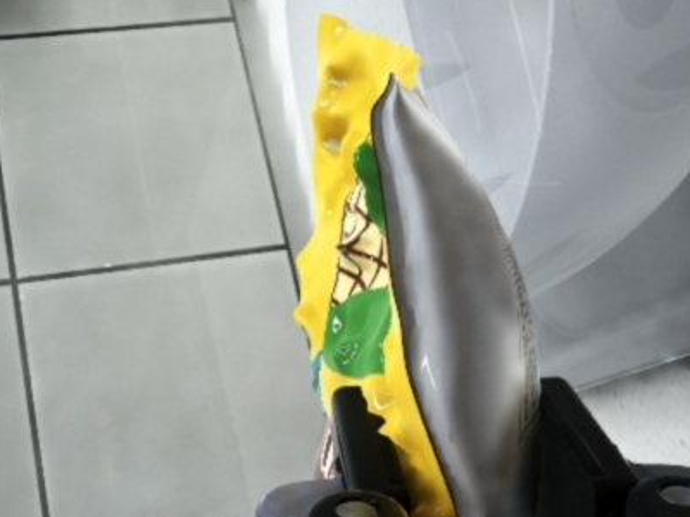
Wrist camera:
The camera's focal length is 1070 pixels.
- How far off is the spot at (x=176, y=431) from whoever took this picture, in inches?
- About 28.3 inches
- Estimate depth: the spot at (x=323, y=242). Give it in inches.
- About 9.3 inches
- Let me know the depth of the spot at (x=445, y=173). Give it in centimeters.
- About 13.2 centimeters
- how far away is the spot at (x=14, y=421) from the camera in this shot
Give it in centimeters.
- About 69.5 centimeters
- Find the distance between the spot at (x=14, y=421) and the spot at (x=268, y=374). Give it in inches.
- About 7.0 inches
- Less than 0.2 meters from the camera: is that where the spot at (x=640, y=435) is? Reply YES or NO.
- NO
